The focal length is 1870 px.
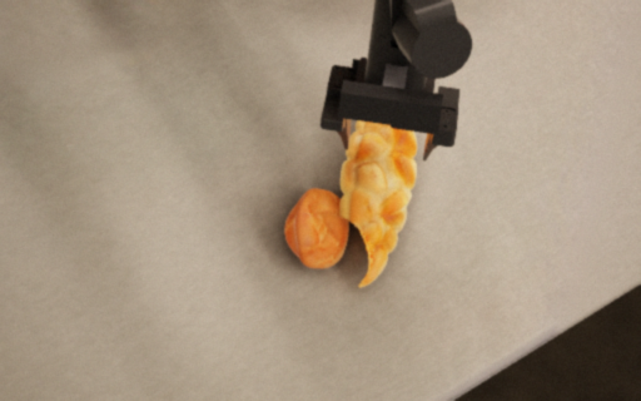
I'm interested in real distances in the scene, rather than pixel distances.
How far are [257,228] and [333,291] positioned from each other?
99mm

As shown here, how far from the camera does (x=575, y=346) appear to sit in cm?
268.3

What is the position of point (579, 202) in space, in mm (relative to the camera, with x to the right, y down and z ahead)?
(264, 2, 1906)

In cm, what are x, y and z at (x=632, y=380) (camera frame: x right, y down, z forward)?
(44.8, 25.8, 267.8)

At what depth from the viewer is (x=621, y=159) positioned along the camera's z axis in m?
1.921

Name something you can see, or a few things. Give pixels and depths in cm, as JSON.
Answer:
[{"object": "golden braided bread", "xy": [383, 212], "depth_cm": 184.9}, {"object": "round orange bread roll", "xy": [321, 209], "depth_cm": 184.3}]

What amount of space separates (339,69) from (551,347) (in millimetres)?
999

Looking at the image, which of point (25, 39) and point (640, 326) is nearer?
point (25, 39)

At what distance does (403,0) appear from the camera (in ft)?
5.358

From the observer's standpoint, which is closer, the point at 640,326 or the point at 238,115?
the point at 238,115

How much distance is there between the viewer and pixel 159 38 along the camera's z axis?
6.272ft

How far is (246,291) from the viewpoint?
6.089ft

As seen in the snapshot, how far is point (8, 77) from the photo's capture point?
1.889m

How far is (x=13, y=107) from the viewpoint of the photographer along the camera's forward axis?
1.882 m

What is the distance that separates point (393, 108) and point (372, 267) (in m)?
0.240

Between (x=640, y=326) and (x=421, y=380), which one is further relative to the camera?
(x=640, y=326)

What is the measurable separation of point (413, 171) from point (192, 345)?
0.282 metres

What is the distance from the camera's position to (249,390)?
1833 mm
